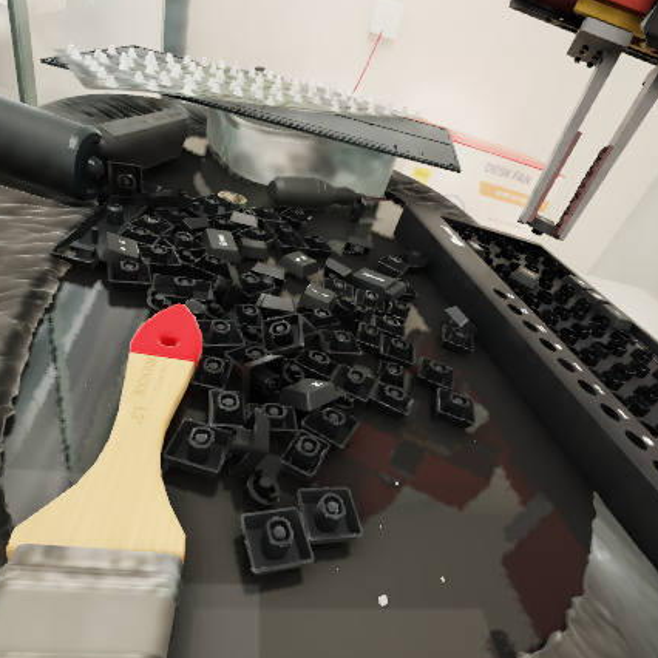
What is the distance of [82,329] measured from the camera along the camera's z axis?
0.587 ft

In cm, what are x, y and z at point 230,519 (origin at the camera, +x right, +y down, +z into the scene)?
(-2.9, 5.8, 12.7)

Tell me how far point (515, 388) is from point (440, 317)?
6.7cm

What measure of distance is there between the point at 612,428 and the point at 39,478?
21.2cm

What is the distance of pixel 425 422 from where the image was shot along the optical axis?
19.2cm

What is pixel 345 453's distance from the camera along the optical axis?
163mm

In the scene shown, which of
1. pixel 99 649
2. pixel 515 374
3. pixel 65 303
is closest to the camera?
pixel 99 649

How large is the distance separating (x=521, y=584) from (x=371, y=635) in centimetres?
5.8

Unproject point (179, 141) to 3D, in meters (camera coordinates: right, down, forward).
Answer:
(-0.106, -0.130, 0.345)

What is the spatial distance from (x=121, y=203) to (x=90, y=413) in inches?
6.69

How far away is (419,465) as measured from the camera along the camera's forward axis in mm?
169

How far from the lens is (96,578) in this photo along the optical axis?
90 mm

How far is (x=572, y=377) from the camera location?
21.4 cm

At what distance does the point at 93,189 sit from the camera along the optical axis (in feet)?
0.879

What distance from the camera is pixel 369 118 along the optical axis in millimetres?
456

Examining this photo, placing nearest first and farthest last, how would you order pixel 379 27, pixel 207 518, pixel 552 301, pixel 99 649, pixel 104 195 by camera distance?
pixel 99 649 < pixel 207 518 < pixel 104 195 < pixel 552 301 < pixel 379 27

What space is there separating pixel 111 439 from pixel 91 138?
192 mm

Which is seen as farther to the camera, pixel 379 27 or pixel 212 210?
pixel 379 27

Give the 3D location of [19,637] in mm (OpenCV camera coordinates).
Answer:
(-59, 59, 78)

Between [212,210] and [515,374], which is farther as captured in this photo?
[212,210]

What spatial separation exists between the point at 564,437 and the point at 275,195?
247 mm

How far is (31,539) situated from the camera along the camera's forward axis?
0.095 metres

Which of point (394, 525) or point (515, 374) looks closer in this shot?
point (394, 525)
